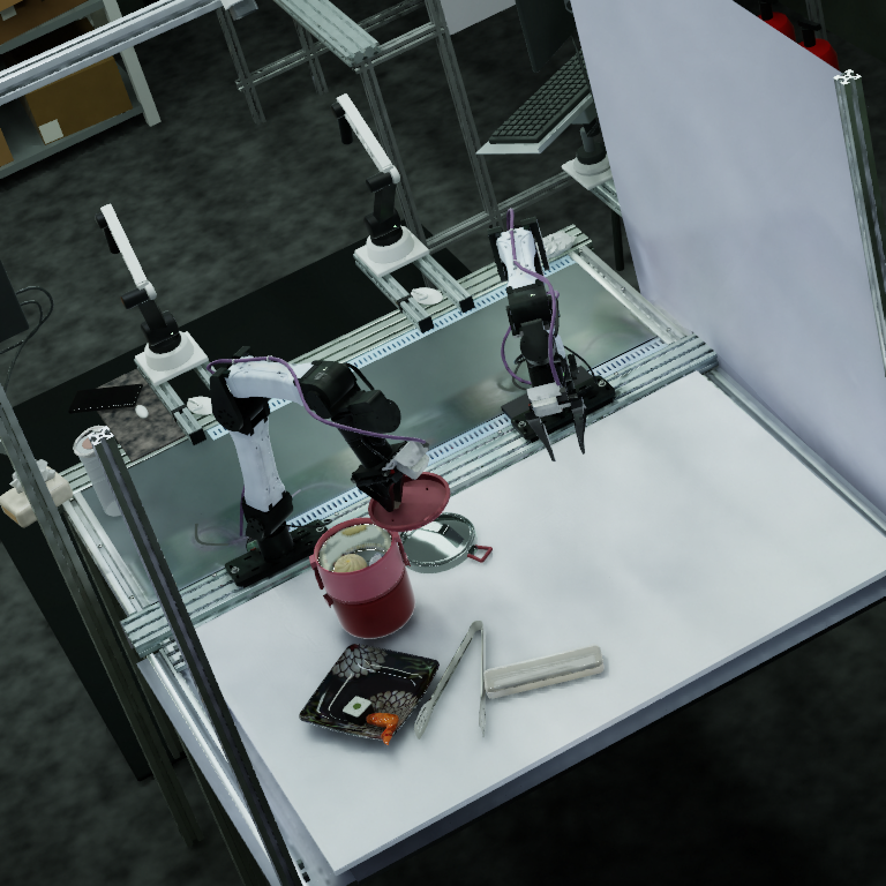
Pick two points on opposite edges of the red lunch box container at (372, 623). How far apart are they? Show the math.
Real size ≈ 14.1 cm
Opposite edges: (339, 621), (412, 591)
Size in pixels = √((412 - 339)² + (621 - 591)²) = 79 px
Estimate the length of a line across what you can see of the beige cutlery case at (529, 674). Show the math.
Real size ≈ 20.3 cm
Opposite edges: (484, 685), (602, 657)
Size in pixels = √((602 - 484)² + (685 - 657)²) = 121 px
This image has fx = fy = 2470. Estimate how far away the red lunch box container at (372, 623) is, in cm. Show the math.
Distance = focal length · real size / size in pixels = 2470 · 14.1 / 79 = 440.8 cm
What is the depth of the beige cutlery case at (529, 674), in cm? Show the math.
Distance = focal length · real size / size in pixels = 2470 · 20.3 / 121 = 414.4 cm
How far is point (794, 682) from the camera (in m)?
5.106
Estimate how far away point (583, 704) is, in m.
4.117
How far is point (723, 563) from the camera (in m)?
4.299
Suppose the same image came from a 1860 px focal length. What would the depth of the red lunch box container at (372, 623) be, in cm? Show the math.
Distance = focal length · real size / size in pixels = 1860 · 14.1 / 79 = 332.0 cm
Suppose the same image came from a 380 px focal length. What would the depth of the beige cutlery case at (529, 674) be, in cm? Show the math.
Distance = focal length · real size / size in pixels = 380 · 20.3 / 121 = 63.8 cm
